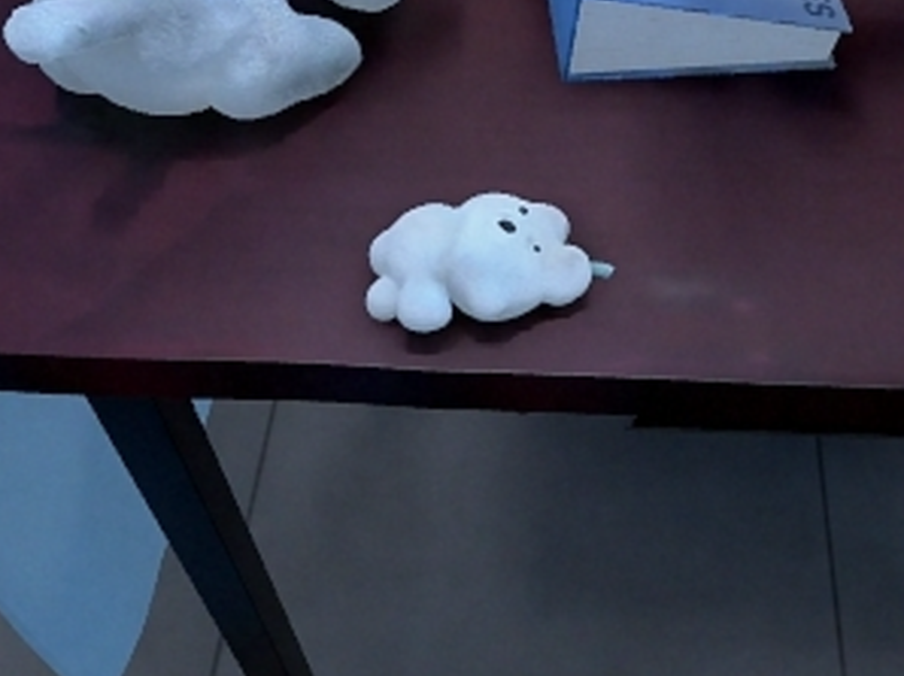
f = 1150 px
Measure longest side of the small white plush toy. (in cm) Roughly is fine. 7
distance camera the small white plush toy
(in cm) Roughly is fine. 40
